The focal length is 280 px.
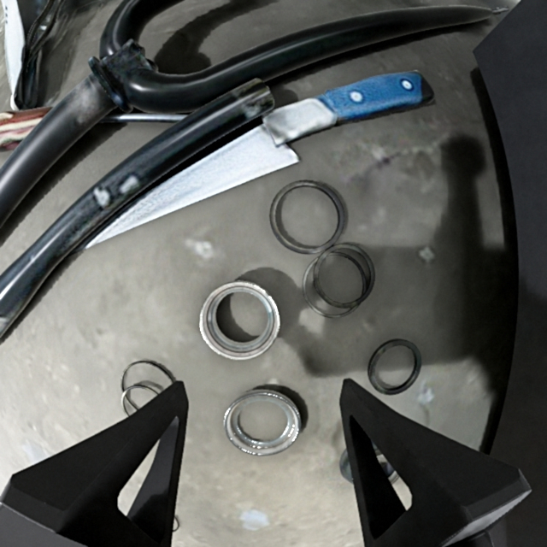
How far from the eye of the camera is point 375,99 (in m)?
0.144

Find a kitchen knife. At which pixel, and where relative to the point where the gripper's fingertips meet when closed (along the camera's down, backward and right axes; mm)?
[220,165], offset (-110, -49, -27)

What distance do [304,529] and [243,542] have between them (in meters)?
0.054

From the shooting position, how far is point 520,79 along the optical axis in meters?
0.087

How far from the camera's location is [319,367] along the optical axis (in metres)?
0.161

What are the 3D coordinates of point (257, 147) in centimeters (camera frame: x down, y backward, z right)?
(-7.4, -15.4, -0.9)

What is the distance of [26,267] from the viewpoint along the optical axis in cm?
12.8

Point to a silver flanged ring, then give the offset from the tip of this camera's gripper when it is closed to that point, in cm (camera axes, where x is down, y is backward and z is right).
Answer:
[213,342], offset (-1.1, -4.1, -2.8)

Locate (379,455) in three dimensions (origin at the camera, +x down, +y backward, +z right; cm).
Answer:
(11.2, -14.1, 6.5)

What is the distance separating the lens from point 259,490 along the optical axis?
160mm

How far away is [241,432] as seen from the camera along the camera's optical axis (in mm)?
157

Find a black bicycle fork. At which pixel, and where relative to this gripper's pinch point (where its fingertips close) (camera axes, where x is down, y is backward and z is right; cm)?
[28, 163], offset (-11.6, -1.6, -14.9)

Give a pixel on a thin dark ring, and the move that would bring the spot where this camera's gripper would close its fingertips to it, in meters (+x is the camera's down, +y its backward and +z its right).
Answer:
(306,184), offset (-0.098, -0.050, 0.023)

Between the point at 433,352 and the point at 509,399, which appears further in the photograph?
the point at 433,352

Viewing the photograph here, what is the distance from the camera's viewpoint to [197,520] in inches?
6.26

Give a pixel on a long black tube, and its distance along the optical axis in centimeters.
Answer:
[107, 187], 13.0 centimeters

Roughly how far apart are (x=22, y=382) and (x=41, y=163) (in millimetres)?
171

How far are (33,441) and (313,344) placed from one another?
259 mm

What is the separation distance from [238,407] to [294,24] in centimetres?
27.5

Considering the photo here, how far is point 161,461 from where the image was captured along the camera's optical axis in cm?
7.9

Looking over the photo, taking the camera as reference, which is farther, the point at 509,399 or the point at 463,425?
the point at 463,425
